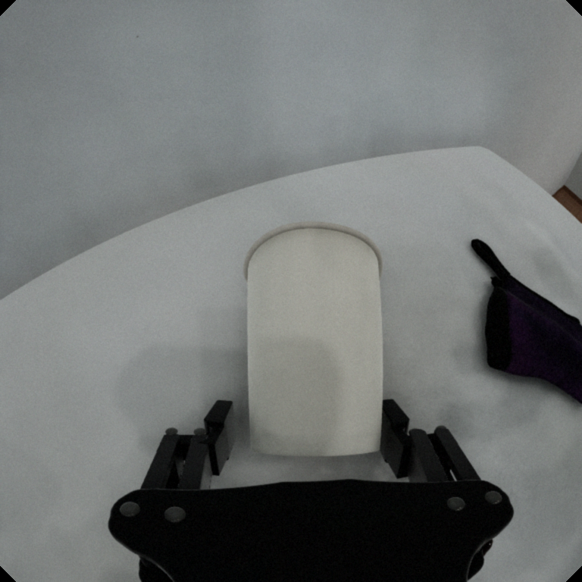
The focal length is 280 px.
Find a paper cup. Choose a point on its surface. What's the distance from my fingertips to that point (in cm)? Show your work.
Where the fingertips would meet: at (305, 422), depth ≈ 10.6 cm
Paper cup: at (320, 330), depth ≈ 9.0 cm
Ahead = object depth - fingertip depth = 9.0 - 10.6 = -1.6 cm
Right of the fingertips ≈ 0.3 cm
Down from the fingertips ≈ -4.2 cm
Straight-line distance = √(ahead² + right² + down²) = √((-1.6)² + 0.3² + (-4.2)²) = 4.5 cm
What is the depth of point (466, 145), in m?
0.41
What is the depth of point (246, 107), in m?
0.20
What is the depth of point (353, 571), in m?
0.03
